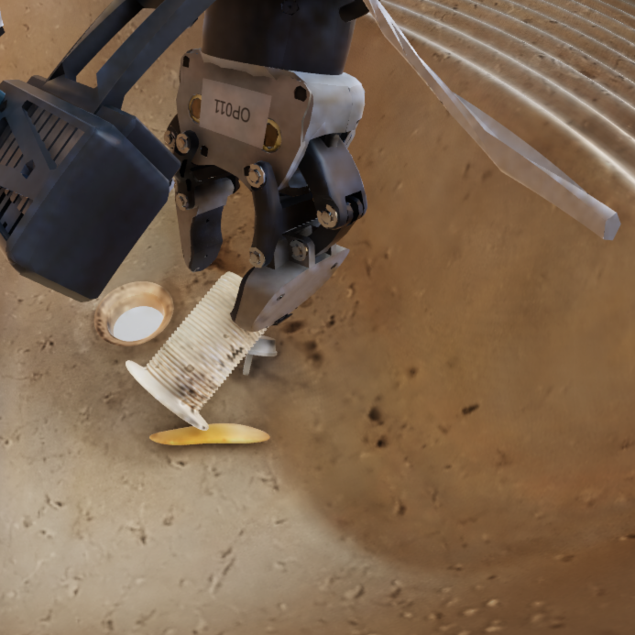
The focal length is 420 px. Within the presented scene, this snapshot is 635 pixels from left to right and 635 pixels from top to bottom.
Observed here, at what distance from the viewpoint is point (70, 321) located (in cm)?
27.2

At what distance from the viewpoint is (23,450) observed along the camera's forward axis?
202 millimetres

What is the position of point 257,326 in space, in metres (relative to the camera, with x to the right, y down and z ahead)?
(-0.026, 0.004, 0.185)

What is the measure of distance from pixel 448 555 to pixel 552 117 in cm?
19.6

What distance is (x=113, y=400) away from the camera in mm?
238

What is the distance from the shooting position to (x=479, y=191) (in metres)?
0.193

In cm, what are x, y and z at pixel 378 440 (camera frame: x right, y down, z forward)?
(3.5, 6.8, 23.0)

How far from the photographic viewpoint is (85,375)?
0.247m

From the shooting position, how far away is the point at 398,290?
0.816 ft

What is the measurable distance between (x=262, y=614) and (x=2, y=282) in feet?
0.984

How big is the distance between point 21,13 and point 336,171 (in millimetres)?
391

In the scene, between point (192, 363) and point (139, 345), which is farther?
point (139, 345)

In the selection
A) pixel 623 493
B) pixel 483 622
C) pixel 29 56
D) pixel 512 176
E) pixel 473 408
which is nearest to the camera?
pixel 512 176

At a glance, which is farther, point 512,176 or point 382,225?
point 382,225

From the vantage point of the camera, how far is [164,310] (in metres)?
0.293

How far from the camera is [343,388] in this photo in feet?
0.832

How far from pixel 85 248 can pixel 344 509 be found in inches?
7.16

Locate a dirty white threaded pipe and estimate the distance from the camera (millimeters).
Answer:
(183,373), 200 millimeters
